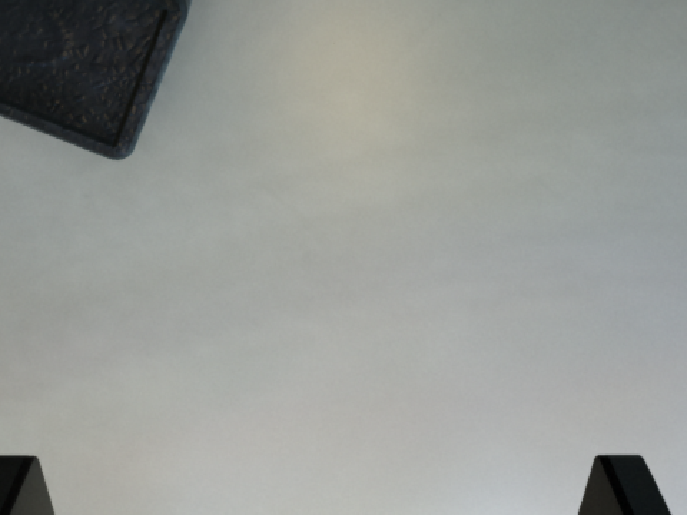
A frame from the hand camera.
Operator: What's the distance to point (298,5) from the camera position? A rough figure will do. Write numbers in words.
Robot: Twenty centimetres.
Operator: What's the distance to point (0,33) from the camera position? A rough figure will do. Write numbers in words.
Robot: Seventeen centimetres.
Operator: What's the distance to point (110,411) from the camera position? A rough figure will do. Write numbers in words.
Robot: Thirty centimetres.
Operator: What's the distance to point (69,402) from the camera position? A rough figure will do. Write numbers in words.
Robot: Thirty centimetres.
Operator: What's the distance to point (455,66) from the camera position? A rough figure will do. Write numbers in words.
Robot: Twenty-two centimetres.
